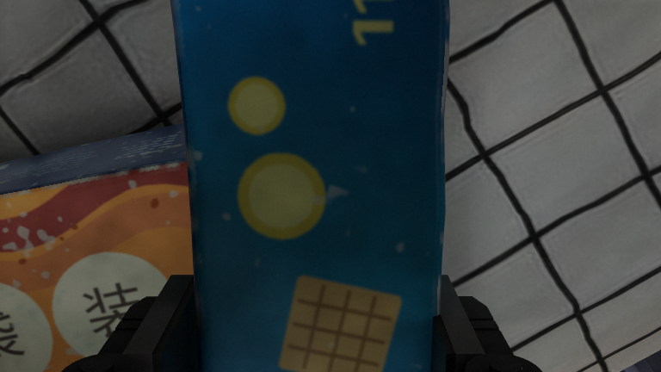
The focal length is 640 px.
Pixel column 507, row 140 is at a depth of 24.4 cm.
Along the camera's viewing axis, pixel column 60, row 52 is 23.4 cm out.
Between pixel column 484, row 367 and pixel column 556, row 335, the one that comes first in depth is pixel column 484, row 367.
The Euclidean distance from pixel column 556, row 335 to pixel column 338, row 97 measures 19.1 cm.
